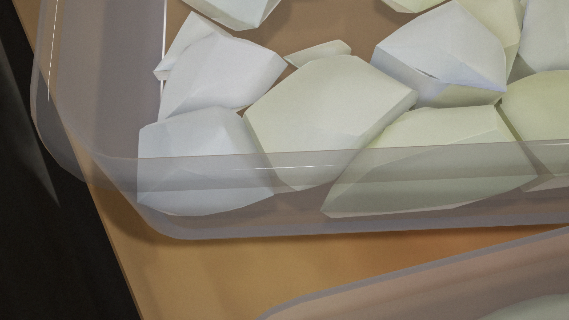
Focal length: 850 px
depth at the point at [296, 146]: 213mm.
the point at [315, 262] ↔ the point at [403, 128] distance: 43mm.
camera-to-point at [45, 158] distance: 280mm.
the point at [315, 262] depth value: 228mm.
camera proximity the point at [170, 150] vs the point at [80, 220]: The point at [170, 150].
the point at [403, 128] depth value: 216mm.
